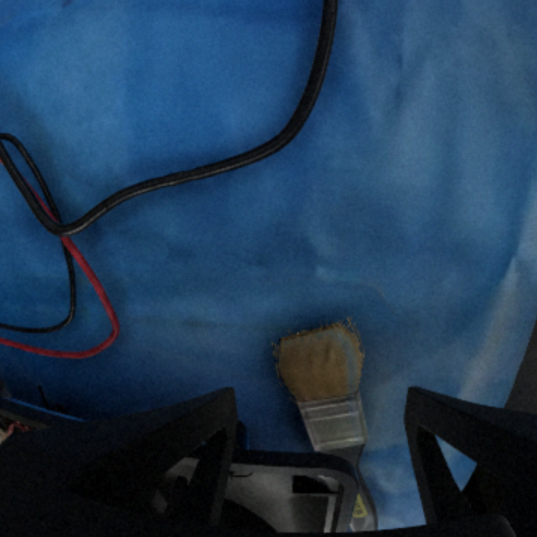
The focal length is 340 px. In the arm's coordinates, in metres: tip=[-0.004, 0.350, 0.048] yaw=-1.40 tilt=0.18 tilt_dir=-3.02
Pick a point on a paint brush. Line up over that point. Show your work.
Paint brush: at (324, 377)
Going straight down, the gripper lands at: (320, 365)
Offset right in the picture ≈ 0.001 m
Offset up in the picture ≈ -0.005 m
Picture right, in the arm's axes = (cos(yaw), sin(yaw)) = (cos(-1.40), sin(-1.40)) = (0.170, -0.985)
Picture up, in the arm's axes = (-sin(yaw), cos(yaw)) = (0.985, 0.170)
Move = offset right · picture right + offset up · picture up = 0.001 · (0.170, -0.985) + (-0.005) · (0.985, 0.170) = (-0.005, -0.002) m
Goal = tip + move = (-0.004, 0.350) + (-0.005, -0.002) = (-0.009, 0.348) m
Length of the move = √((-0.005)² + (-0.002)²) = 0.005 m
Lined up before moving (within 0.02 m)? 0.005 < 0.02, so yes
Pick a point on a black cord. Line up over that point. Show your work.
Black cord: at (152, 183)
Going straight down, the gripper lands at: (320, 365)
Offset right in the picture ≈ -0.056 m
Offset up in the picture ≈ 0.071 m
Picture right, in the arm's axes = (cos(yaw), sin(yaw)) = (cos(-1.40), sin(-1.40)) = (0.170, -0.985)
Picture up, in the arm's axes = (-sin(yaw), cos(yaw)) = (0.985, 0.170)
Move = offset right · picture right + offset up · picture up = -0.056 · (0.170, -0.985) + 0.071 · (0.985, 0.170) = (0.060, 0.067) m
Goal = tip + move = (-0.004, 0.350) + (0.060, 0.067) = (0.056, 0.417) m
Length of the move = √(0.060² + 0.067²) = 0.090 m
Lined up before moving (within 0.02 m)? 0.090 ≥ 0.02, so no
